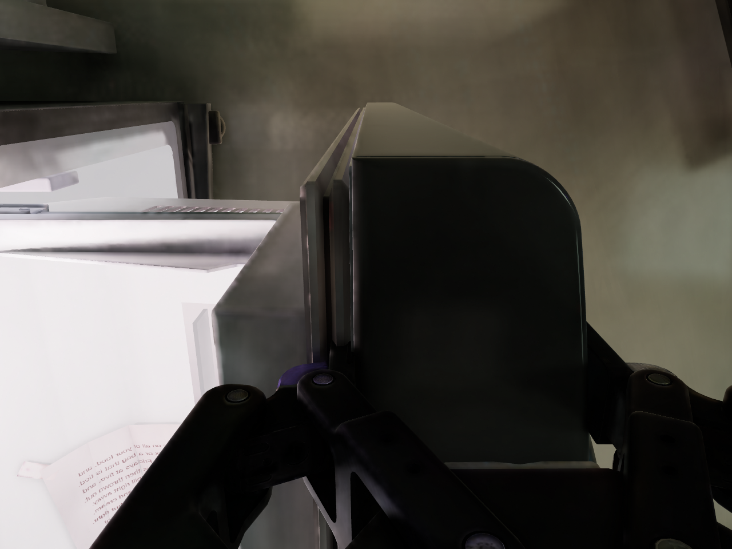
(1) Tell me how far into the scene the spot at column 332, row 110 sits, measured from the camera. Report lengths in centimeters.
Solution: 81.2 cm
(2) For the log: distance between the spot at column 604, row 362 and the spot at column 538, row 449? Report lengths in centimeters.
Solution: 3.0 cm
(3) What's the z-distance of the spot at column 628, row 475 from the camera? Report lengths in centimeters.
Solution: 8.6 cm
